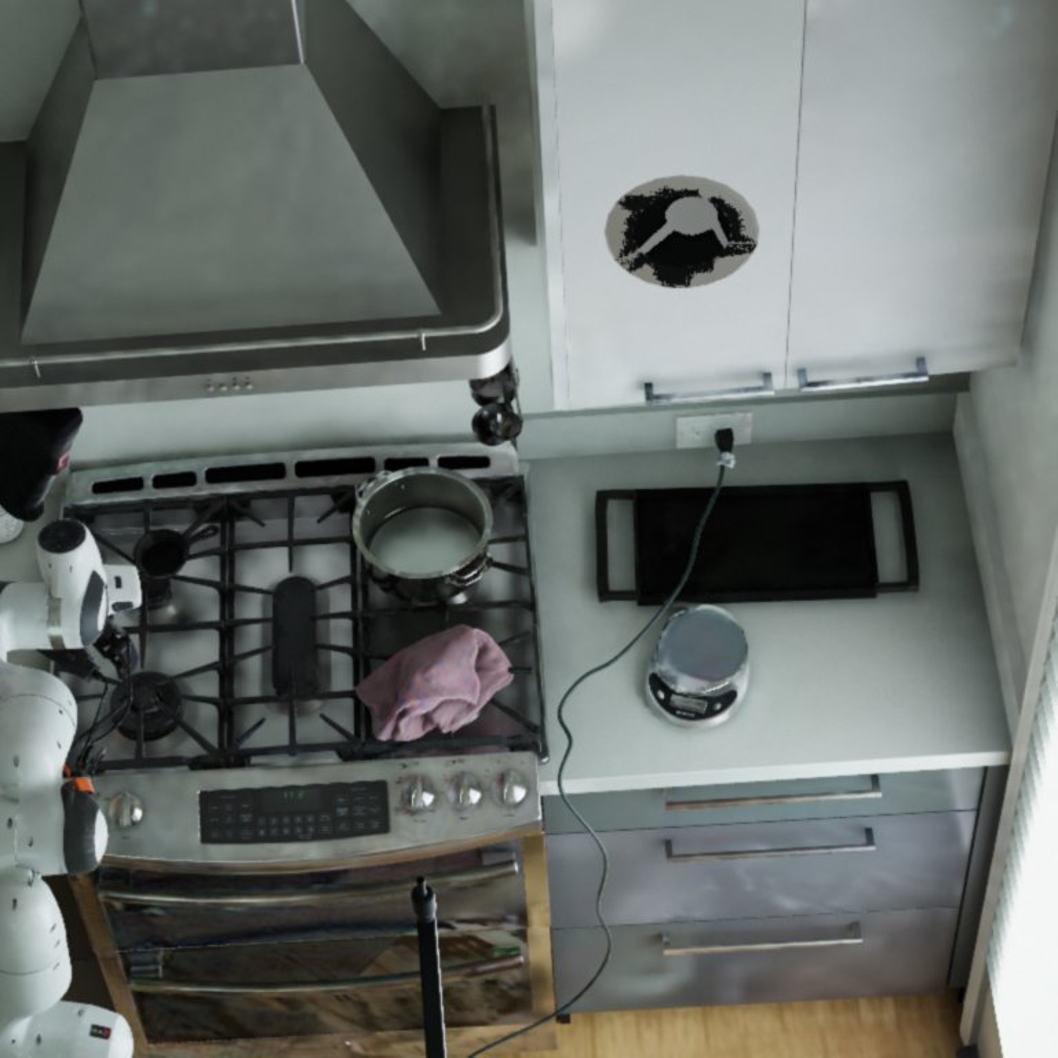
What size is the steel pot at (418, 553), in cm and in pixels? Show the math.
Real size: about 22.8 cm
Opposite edges: (422, 467), (422, 603)
Size in pixels = 603 - 467 = 136 px
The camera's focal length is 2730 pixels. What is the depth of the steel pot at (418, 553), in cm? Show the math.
Depth = focal length * real size / size in pixels = 2730 * 22.8 / 136 = 457.7 cm
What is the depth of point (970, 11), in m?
3.404
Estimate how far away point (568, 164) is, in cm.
358.6
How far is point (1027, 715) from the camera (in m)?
4.005
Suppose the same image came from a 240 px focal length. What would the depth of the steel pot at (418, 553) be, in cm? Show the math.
Depth = focal length * real size / size in pixels = 240 * 22.8 / 136 = 40.2 cm
